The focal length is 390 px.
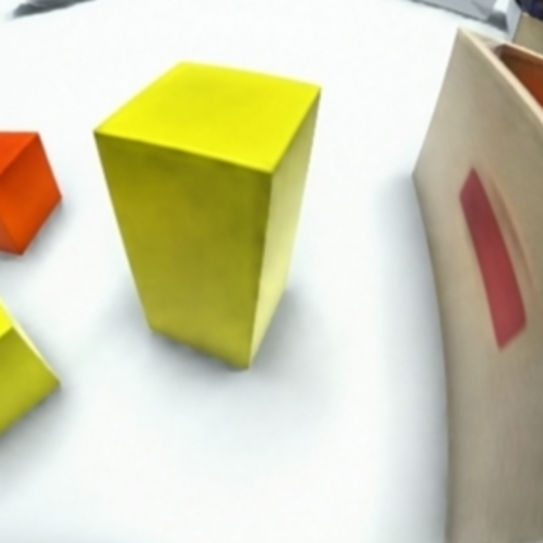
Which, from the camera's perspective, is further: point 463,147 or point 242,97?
point 463,147

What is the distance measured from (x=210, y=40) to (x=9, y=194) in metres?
0.19

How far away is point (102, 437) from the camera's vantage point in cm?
8.0

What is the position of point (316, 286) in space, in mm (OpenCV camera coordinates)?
(13, 4, 112)

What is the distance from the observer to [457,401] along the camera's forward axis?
87mm

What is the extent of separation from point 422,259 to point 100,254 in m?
0.10

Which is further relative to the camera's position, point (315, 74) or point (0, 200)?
point (315, 74)

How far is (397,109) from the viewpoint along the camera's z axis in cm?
18.3

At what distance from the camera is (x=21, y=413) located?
7.8 centimetres

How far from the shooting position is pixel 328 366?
0.10m

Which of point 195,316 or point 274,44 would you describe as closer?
point 195,316

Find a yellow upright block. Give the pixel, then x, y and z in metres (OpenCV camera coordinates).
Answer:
(188,170), at (-0.011, -0.014, 0.051)

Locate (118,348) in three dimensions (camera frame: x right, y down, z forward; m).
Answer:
(-0.039, 0.020, 0.094)

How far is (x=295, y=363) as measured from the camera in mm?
97

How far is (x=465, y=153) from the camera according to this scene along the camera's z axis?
99 mm

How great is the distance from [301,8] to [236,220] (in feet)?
1.10

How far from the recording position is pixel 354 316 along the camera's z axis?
107 mm

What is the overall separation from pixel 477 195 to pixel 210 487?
0.314ft
